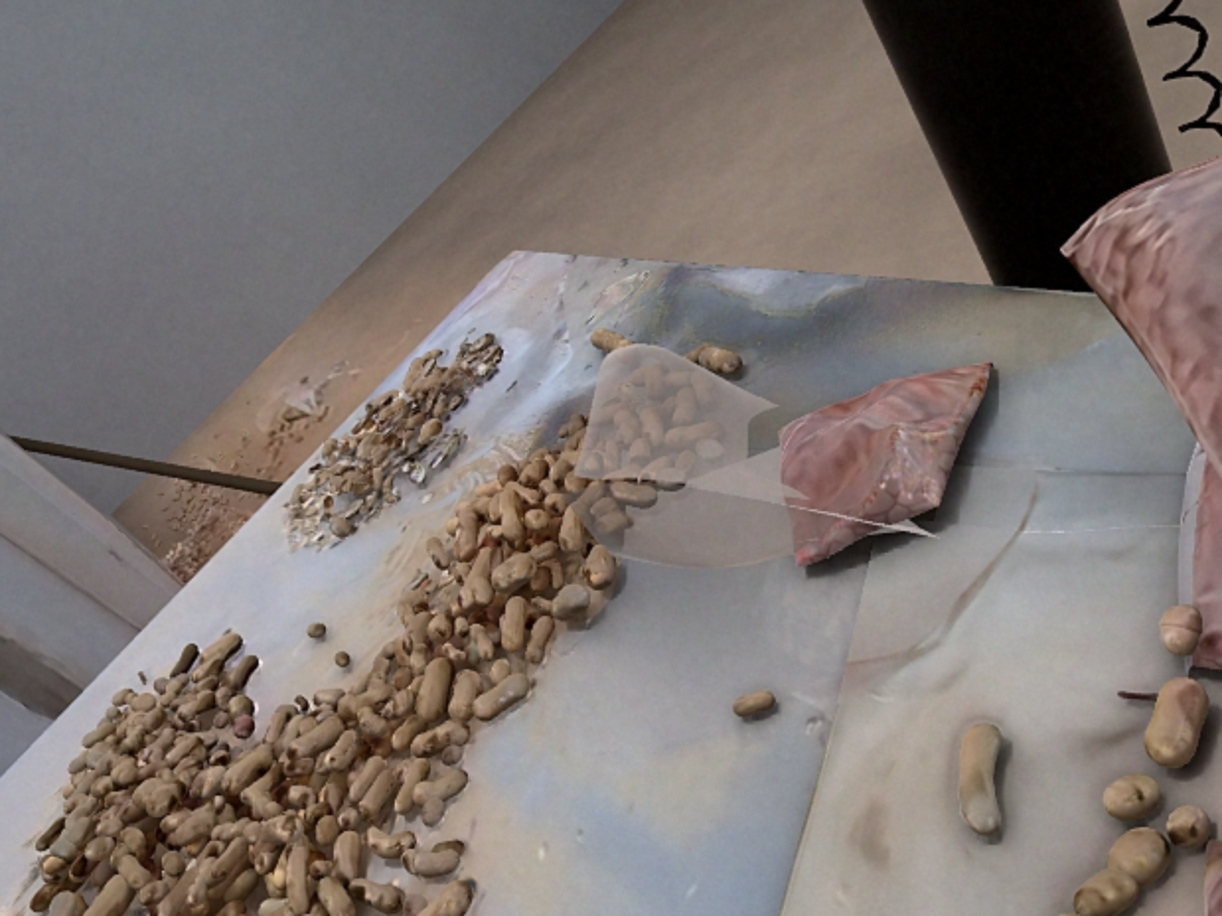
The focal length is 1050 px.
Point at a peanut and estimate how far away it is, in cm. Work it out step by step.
Pixel: (1187, 711)
Endpoints: (1162, 765), (1191, 679)
Apparent size = sqrt((1191 - 1162)^2 + (765 - 679)^2) = 91 px
Real size ≈ 3.5 cm
Depth = focal length * real size / apparent size = 1050 * 3.5 / 91 = 40.4 cm
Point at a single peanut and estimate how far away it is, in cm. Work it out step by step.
Pixel: (980, 743)
Endpoints: (978, 832), (980, 724)
Apparent size = sqrt((980 - 978)^2 + (832 - 724)^2) = 108 px
Real size ≈ 4.4 cm
Depth = focal length * real size / apparent size = 1050 * 4.4 / 108 = 42.8 cm
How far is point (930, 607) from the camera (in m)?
0.511
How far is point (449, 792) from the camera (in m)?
0.611
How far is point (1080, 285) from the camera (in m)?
0.848
